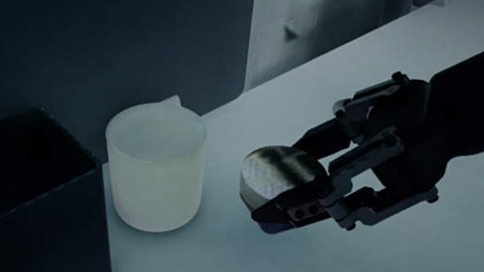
1. What's the camera depth reading for the white cup at (163,134)? Answer in millimeters. Answer in JSON.
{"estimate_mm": 411}
2. What's the camera depth reading for the black box at (39,253)? Answer in millimeters. Answer in JSON.
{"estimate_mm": 268}
3. Measure longest side of the white cup at (163,134). Answer in millimeters. Answer in JSON.
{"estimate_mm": 108}
4. Give your best guess for how wide the white cup at (163,134) is. Answer in millimeters. Answer in JSON.
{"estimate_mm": 75}
5. what is distance between the white cup at (163,134) and the black box at (39,253)
Answer in millimeters. Answer in JSON.
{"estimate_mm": 168}
